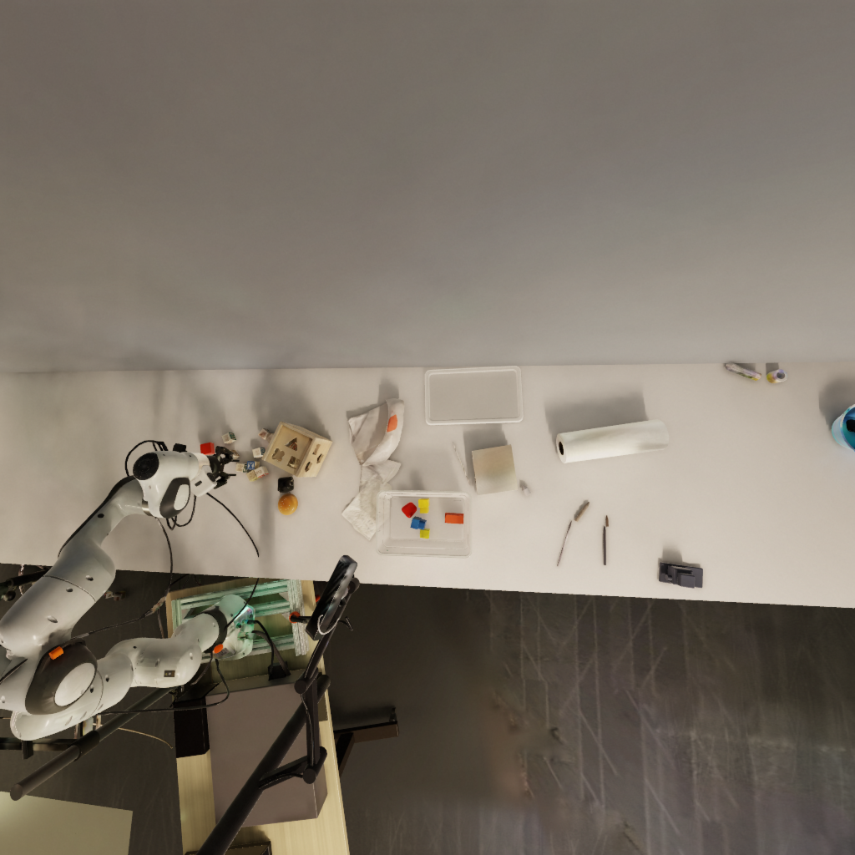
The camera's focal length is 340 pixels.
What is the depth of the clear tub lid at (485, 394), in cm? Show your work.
Physical size ≈ 33.8 cm
Edges: (425, 398), (521, 393)
Size in the image = √((521 − 425)² + (398 − 393)²) = 96 px
Distance = focal length × physical size ÷ size in the image = 340 × 33.8 ÷ 96 = 119.7 cm
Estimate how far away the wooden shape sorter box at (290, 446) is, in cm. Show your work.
Physical size ≈ 19.2 cm
Edges: (272, 437), (322, 462)
Size in the image = √((322 − 272)² + (462 − 437)²) = 56 px
Distance = focal length × physical size ÷ size in the image = 340 × 19.2 ÷ 56 = 116.6 cm
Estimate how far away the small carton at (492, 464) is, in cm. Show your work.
Physical size ≈ 14.7 cm
Edges: (490, 447), (497, 492)
Size in the image = √((497 − 490)² + (492 − 447)²) = 46 px
Distance = focal length × physical size ÷ size in the image = 340 × 14.7 ÷ 46 = 108.7 cm
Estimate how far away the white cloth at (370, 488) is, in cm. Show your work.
Physical size ≈ 24.9 cm
Edges: (355, 530), (381, 462)
Size in the image = √((381 − 355)² + (530 − 462)²) = 73 px
Distance = focal length × physical size ÷ size in the image = 340 × 24.9 ÷ 73 = 116.0 cm
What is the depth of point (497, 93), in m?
0.34
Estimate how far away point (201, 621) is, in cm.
110.7
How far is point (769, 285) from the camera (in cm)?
67.9
